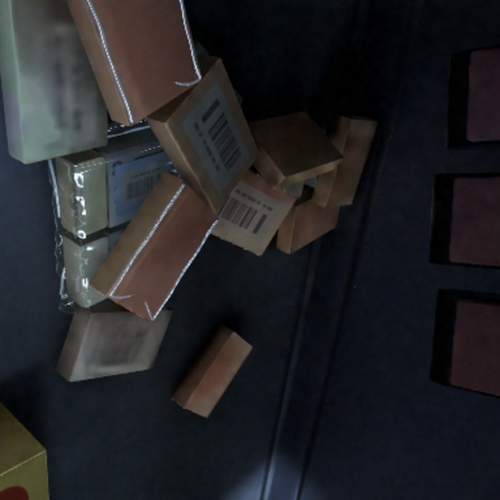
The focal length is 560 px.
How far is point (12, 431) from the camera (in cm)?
16.5
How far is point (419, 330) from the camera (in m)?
0.279
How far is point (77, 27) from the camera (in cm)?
13.3
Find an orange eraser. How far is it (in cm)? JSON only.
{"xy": [177, 224], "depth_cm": 17.3}
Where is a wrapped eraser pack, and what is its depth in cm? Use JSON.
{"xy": [83, 223], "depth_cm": 15.6}
